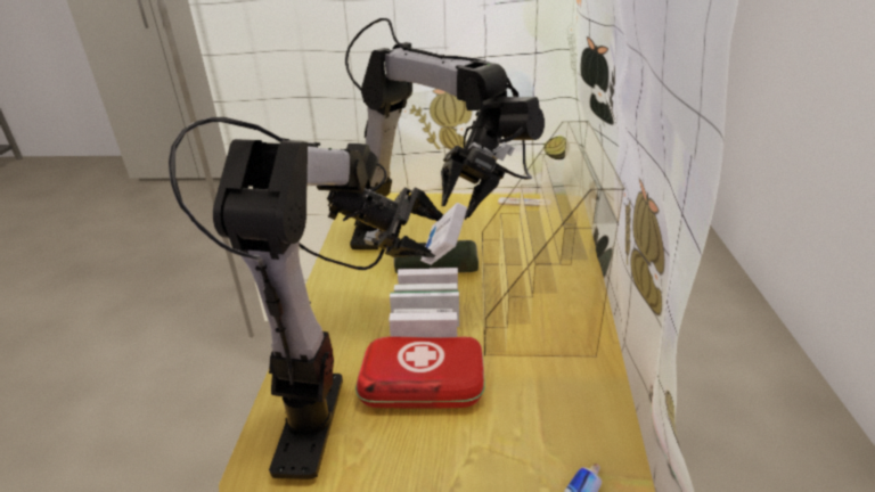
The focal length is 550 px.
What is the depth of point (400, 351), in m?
0.948
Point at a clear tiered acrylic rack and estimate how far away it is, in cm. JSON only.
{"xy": [538, 289], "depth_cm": 92.3}
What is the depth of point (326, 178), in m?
0.800
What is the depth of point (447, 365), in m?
0.916
